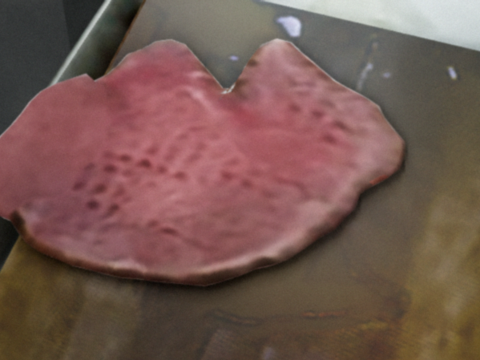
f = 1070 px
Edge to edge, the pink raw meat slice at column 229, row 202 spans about 15.9 centimetres.
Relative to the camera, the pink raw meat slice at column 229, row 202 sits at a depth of 44.2 centimetres.
